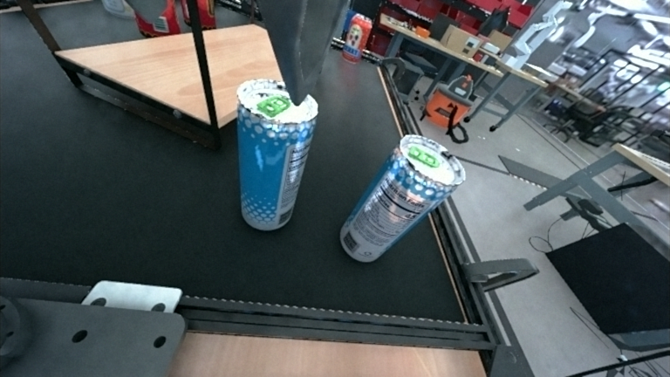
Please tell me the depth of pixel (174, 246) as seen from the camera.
About 7.1 inches.
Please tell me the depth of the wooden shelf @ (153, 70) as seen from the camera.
About 10.4 inches.
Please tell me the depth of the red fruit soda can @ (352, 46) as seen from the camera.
About 25.8 inches.
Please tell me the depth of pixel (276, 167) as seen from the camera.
About 5.7 inches.
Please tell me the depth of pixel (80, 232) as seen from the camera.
About 6.5 inches.
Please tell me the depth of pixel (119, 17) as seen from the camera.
About 16.3 inches.
